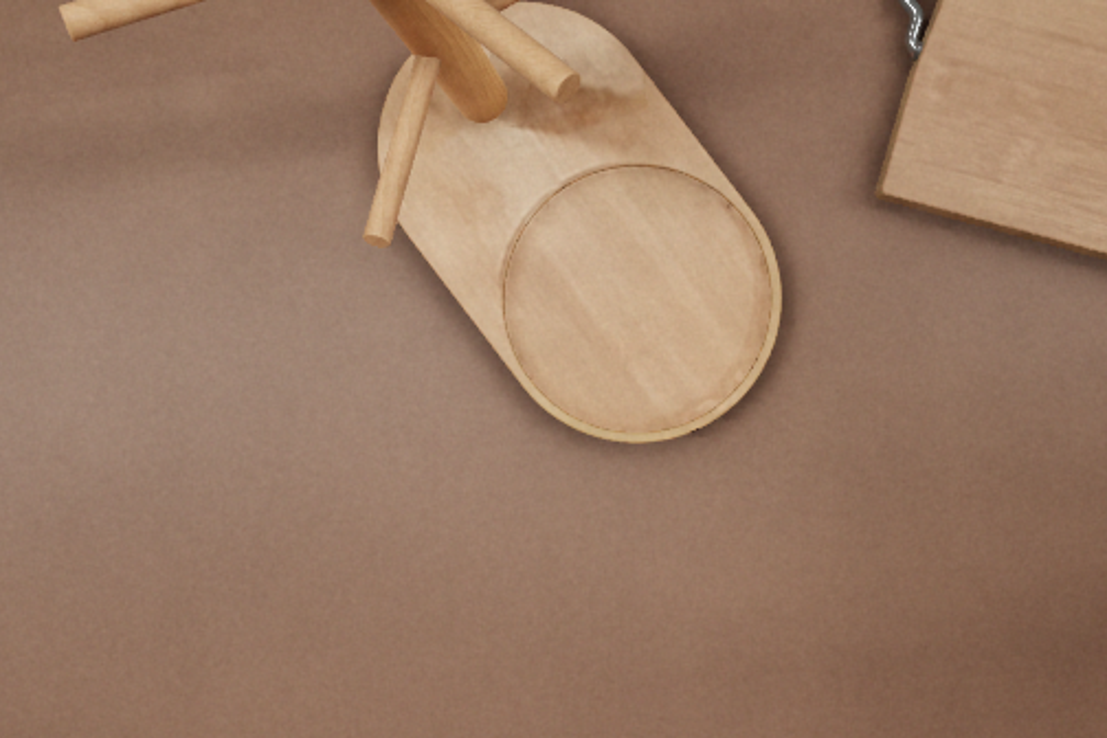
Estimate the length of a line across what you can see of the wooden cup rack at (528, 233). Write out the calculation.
Physical span: about 13.0 cm
Edge pixels: (459, 301), (658, 89)
Span in the image = sqrt((658 - 459)^2 + (301 - 89)^2) = 291 px
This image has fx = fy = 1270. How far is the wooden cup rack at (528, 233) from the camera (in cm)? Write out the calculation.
Distance = focal length * physical span / span in the image = 1270 * 13.0 / 291 = 56.7 cm
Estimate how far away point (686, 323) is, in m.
0.569
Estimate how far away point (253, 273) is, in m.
0.596
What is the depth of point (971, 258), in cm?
57.3
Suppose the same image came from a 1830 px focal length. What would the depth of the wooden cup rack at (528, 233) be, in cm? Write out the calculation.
Distance = focal length * physical span / span in the image = 1830 * 13.0 / 291 = 81.8 cm
